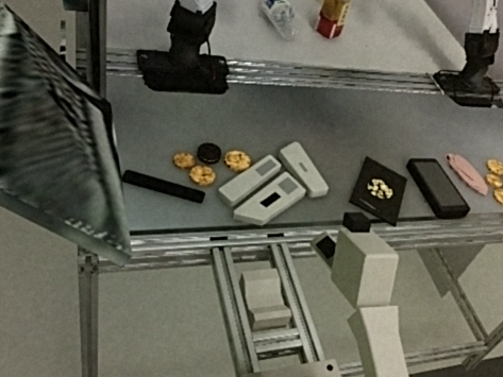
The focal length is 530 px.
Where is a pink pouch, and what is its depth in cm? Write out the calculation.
Pixel: (474, 182)
Opposite edges: (448, 154), (486, 192)
Apparent span = √((486 - 448)² + (192 - 154)²) = 54 px
Real span ≈ 12.8 cm
Distance = focal length × real span / apparent span = 530 × 12.8 / 54 = 125.6 cm
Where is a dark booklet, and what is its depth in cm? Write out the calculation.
Pixel: (382, 193)
Opposite edges: (357, 178), (401, 203)
Apparent span = √((401 - 357)² + (203 - 178)²) = 51 px
Real span ≈ 10.1 cm
Distance = focal length × real span / apparent span = 530 × 10.1 / 51 = 105.0 cm
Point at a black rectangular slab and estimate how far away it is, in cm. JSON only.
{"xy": [438, 198], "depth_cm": 108.1}
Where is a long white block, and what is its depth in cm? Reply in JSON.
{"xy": [256, 178], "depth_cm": 98.7}
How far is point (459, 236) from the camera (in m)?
1.082
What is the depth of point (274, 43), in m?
1.418
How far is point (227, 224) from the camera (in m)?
0.911
